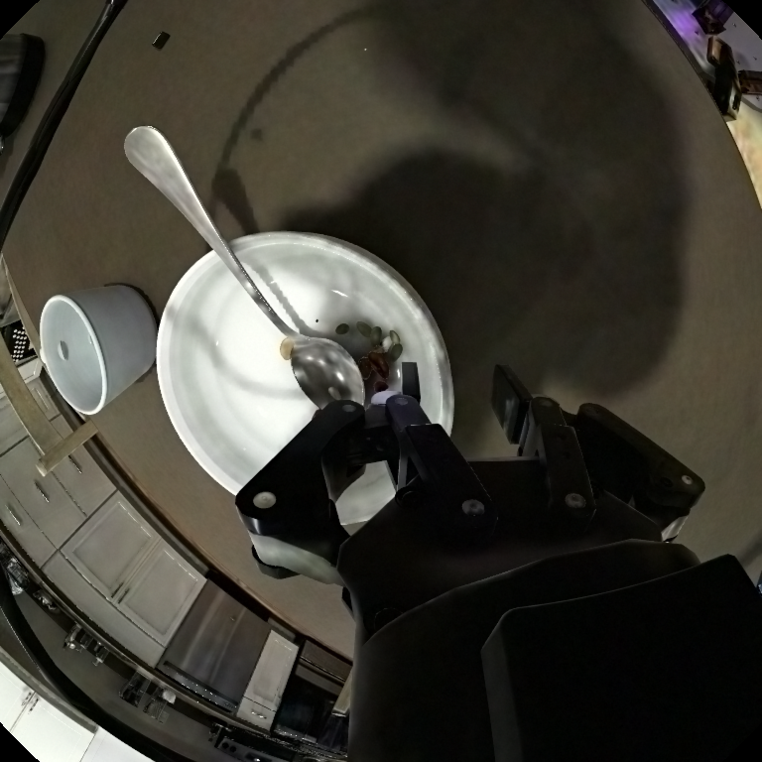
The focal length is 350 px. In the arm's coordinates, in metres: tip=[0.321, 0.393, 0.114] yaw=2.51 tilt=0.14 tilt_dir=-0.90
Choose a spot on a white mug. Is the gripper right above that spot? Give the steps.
White mug: pixel (84, 362)
Where the gripper would land: (450, 349)
Error right in the picture ≈ -0.293 m
Error up in the picture ≈ -0.013 m
Picture right, in the arm's axes = (cos(yaw), sin(yaw)) = (cos(2.51), sin(2.51)) = (-0.807, 0.590)
Picture up, in the arm's axes = (-sin(yaw), cos(yaw)) = (-0.590, -0.807)
Move = error right × picture right + error up × picture up = -0.293 × (-0.807, 0.590) + (-0.013) × (-0.590, -0.807) = (0.244, -0.162) m
Target = tip + move = (0.321, 0.393) + (0.244, -0.162) = (0.565, 0.231) m
Distance to move = √(0.244² + (-0.162)²) = 0.293 m
Lined up (within 0.02 m)? 0.293 ≥ 0.02, so no
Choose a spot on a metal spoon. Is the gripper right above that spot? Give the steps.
Metal spoon: pixel (316, 368)
Where the gripper would land: (450, 349)
Error right in the picture ≈ -0.081 m
Error up in the picture ≈ -0.012 m
Picture right, in the arm's axes = (cos(yaw), sin(yaw)) = (cos(2.51), sin(2.51)) = (-0.807, 0.590)
Picture up, in the arm's axes = (-sin(yaw), cos(yaw)) = (-0.590, -0.807)
Move = error right × picture right + error up × picture up = -0.081 × (-0.807, 0.590) + (-0.012) × (-0.590, -0.807) = (0.072, -0.038) m
Target = tip + move = (0.321, 0.393) + (0.072, -0.038) = (0.393, 0.355) m
Distance to move = √(0.072² + (-0.038)²) = 0.081 m
Lined up (within 0.02 m)? 0.081 ≥ 0.02, so no
